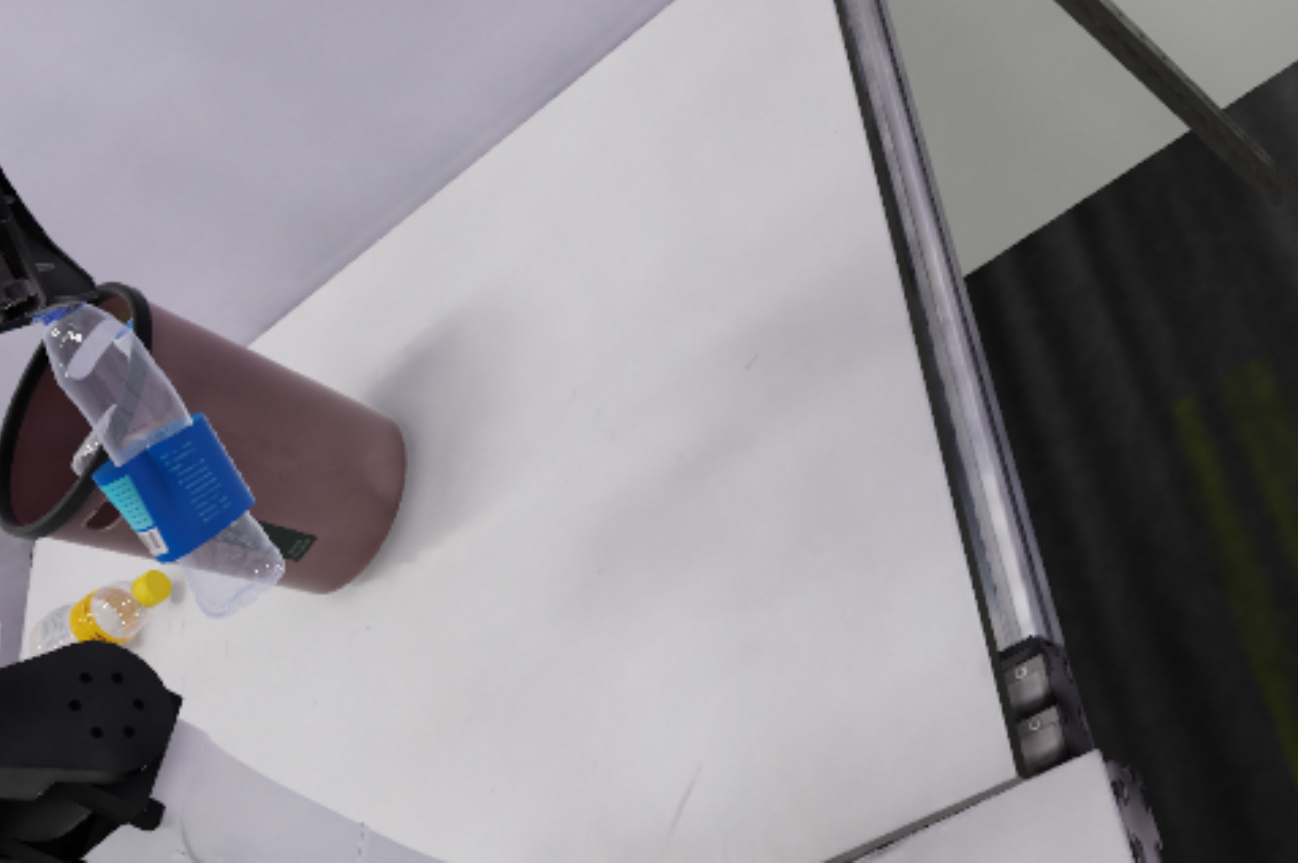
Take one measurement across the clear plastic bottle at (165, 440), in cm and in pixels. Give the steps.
Physical size ≈ 7.4 cm
Opposite edges: (103, 490), (202, 412)
Apparent size = √((202 − 103)² + (490 − 412)²) = 126 px
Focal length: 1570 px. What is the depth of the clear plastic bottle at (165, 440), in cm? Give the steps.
Depth = focal length × physical size / apparent size = 1570 × 7.4 / 126 = 92.2 cm
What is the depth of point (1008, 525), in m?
0.891
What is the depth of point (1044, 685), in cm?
83.7
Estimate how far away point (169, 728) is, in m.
0.690
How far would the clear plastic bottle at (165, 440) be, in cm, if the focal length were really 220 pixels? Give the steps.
Depth = focal length × physical size / apparent size = 220 × 7.4 / 126 = 12.9 cm
